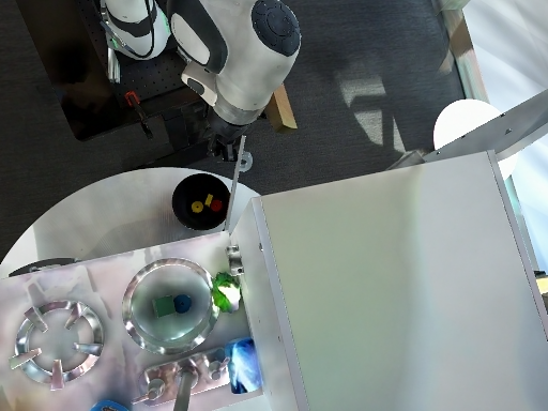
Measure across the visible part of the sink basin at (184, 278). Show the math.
Real span: about 16.8 cm
Edge pixels: (159, 260), (180, 354)
Span in the image = sqrt((180 - 159)^2 + (354 - 260)^2) = 96 px
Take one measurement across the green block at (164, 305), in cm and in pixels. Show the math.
Real span: about 3.6 cm
Edge pixels: (154, 308), (174, 303)
Span in the image = sqrt((174 - 154)^2 + (308 - 303)^2) = 21 px
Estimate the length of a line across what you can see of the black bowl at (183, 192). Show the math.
Real span: about 17.3 cm
Edge pixels: (201, 173), (201, 230)
Span in the image = 230 - 173 = 57 px
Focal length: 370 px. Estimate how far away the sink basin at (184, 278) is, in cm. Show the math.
Depth = focal length * real span / span in the image = 370 * 16.8 / 96 = 64.8 cm
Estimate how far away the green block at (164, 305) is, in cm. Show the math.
Depth = focal length * real span / span in the image = 370 * 3.6 / 21 = 63.4 cm
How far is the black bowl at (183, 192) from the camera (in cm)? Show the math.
Depth = focal length * real span / span in the image = 370 * 17.3 / 57 = 112.3 cm
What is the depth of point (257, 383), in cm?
59.7
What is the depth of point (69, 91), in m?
1.032
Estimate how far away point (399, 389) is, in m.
0.315
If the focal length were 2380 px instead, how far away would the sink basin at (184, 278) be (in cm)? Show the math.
Depth = focal length * real span / span in the image = 2380 * 16.8 / 96 = 416.5 cm
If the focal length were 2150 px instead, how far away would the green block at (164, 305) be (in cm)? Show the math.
Depth = focal length * real span / span in the image = 2150 * 3.6 / 21 = 368.6 cm
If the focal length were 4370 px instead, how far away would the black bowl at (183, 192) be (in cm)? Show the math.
Depth = focal length * real span / span in the image = 4370 * 17.3 / 57 = 1326.3 cm
